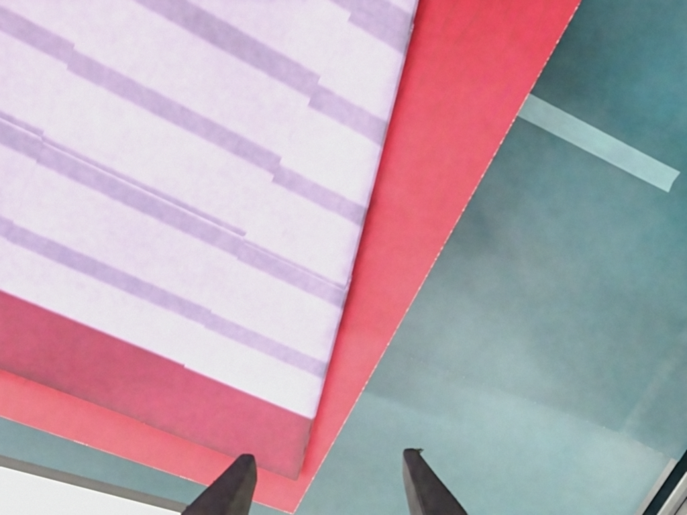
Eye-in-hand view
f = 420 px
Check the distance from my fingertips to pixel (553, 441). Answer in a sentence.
Measured at the fingertips, my distance to pixel (553, 441) is 223 mm.

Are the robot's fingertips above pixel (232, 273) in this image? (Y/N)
N.

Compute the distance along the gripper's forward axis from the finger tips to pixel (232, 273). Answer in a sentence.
Along where the gripper points, the separation between its tips and pixel (232, 273) is 48 mm.

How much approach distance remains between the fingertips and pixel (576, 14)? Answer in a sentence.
The along-axis distance from the fingertips to pixel (576, 14) works out to 174 mm.

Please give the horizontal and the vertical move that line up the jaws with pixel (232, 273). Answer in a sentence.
The horizontal and vertical correction to target pixel (232, 273) is 32 mm to the left and 25 mm up.

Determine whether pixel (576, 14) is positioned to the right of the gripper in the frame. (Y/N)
Y

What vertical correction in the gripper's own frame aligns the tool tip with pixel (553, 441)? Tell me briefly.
Shift 141 mm down.

